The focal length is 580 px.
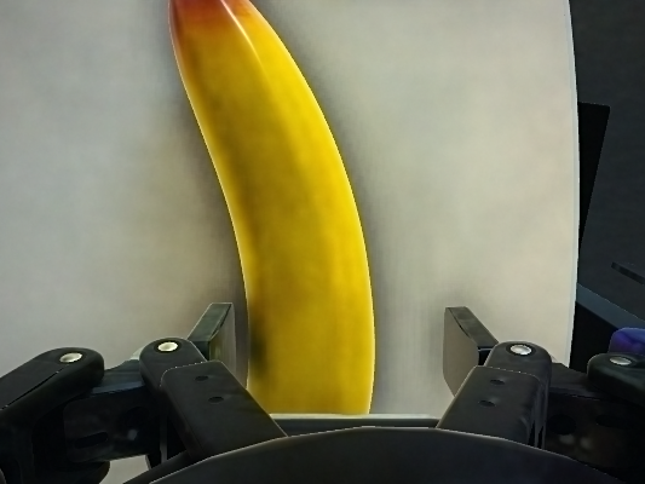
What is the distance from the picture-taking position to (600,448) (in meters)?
0.115

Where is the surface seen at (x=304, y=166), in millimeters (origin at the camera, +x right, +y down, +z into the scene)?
(-5, -19, 144)

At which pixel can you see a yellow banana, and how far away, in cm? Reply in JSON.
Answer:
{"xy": [245, 111], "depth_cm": 14.3}

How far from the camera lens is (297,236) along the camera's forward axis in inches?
5.73

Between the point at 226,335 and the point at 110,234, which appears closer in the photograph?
the point at 226,335

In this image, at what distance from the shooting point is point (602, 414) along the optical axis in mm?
114

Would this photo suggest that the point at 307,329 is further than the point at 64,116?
No

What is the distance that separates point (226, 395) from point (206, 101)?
82 millimetres

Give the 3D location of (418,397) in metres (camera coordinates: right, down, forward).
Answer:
(0.032, 0.052, 0.193)

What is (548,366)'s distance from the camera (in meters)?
0.117

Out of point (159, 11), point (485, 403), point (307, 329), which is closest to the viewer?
point (485, 403)

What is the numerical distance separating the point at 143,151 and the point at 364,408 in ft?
0.335

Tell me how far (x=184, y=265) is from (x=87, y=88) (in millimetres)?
61

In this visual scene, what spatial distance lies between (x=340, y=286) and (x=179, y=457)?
0.072 metres

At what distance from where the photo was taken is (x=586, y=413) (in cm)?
11.5

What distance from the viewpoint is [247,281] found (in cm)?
15.7

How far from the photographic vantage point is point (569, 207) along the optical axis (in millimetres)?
182

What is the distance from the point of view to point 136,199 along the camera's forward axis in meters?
0.181
